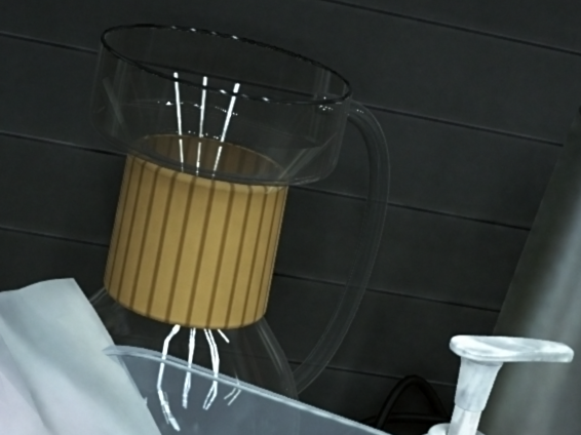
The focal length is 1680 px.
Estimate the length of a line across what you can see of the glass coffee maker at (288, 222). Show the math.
True size ≈ 12.9 cm
Opposite edges: (121, 189), (379, 240)
Size in the image = √((379 − 121)² + (240 − 189)²) = 263 px
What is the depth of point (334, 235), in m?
0.87
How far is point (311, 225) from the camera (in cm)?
86.8
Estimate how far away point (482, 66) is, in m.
0.85
